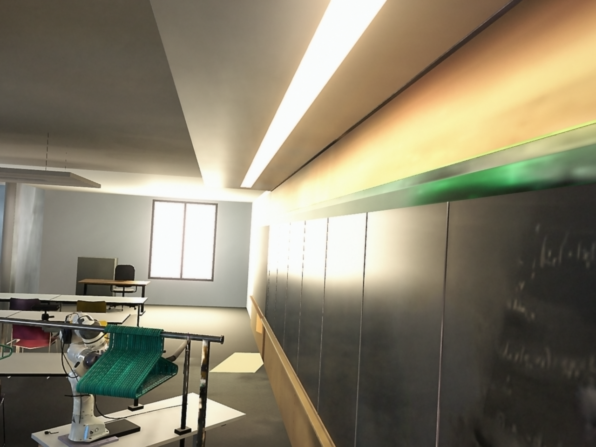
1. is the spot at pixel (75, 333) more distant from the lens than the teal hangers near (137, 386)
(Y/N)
Y.
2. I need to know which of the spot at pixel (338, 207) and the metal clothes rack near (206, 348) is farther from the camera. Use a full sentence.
Between the spot at pixel (338, 207) and the metal clothes rack near (206, 348), the one lying at greater depth is the spot at pixel (338, 207).
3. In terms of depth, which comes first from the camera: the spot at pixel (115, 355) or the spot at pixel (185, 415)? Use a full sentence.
The spot at pixel (115, 355) and the spot at pixel (185, 415) differ in depth, and the closer of them is the spot at pixel (115, 355).
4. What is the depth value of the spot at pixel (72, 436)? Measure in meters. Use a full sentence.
The distance between the lens and the spot at pixel (72, 436) is 2.95 m.
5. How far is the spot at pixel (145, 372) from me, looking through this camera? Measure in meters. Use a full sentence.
The estimated depth of the spot at pixel (145, 372) from the camera is 2.01 m.
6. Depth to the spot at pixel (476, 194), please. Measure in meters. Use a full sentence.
From the viewpoint of this photo, the spot at pixel (476, 194) is 1.68 m away.
